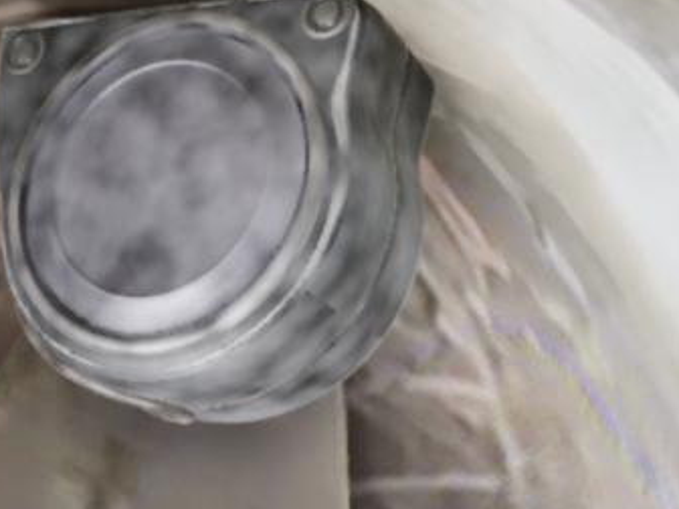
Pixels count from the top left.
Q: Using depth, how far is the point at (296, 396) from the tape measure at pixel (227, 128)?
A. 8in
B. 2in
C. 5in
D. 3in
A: B
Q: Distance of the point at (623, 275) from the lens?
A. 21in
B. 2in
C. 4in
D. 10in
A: D
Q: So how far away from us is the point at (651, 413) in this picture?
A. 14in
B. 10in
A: B
